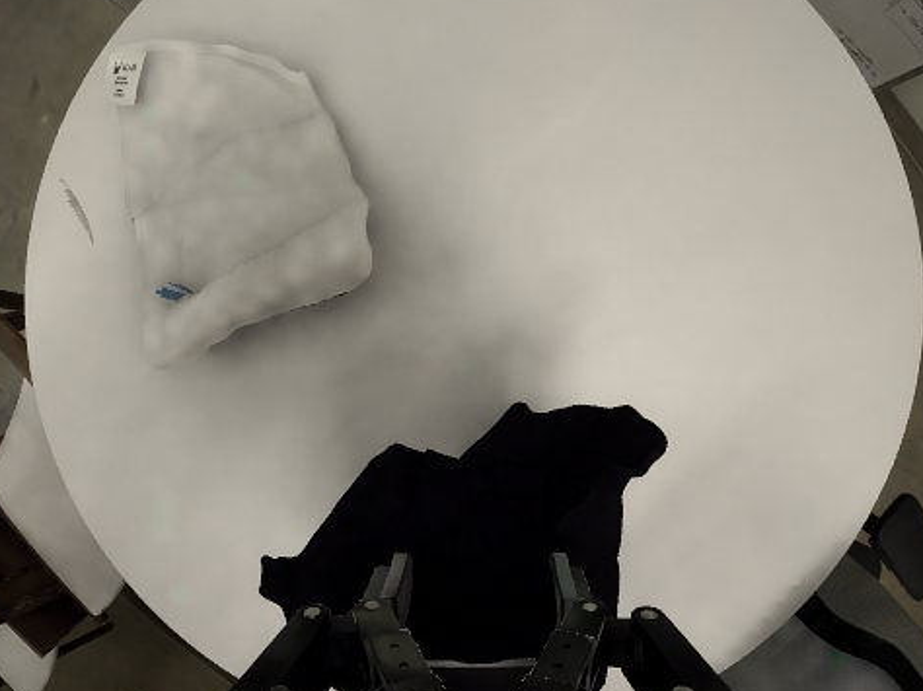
Give me the depth of the white cloth near <244, 129>. I need it in centimeters. Use a full sentence.
The range from the camera to the white cloth near <244, 129> is 33.6 cm.
Operator check: the white cloth near <244, 129> left or right of TCP? Use a full sentence.
To line up with the white cloth near <244, 129>, the gripper must shift left.
In the eye-in-hand camera, how far vertically is the white cloth near <244, 129> from the gripper's approach line in centimeters? Use a full sentence.
The up/down move of the end effector in its own frame that lines it up with the white cloth near <244, 129> is 23.4 cm up.
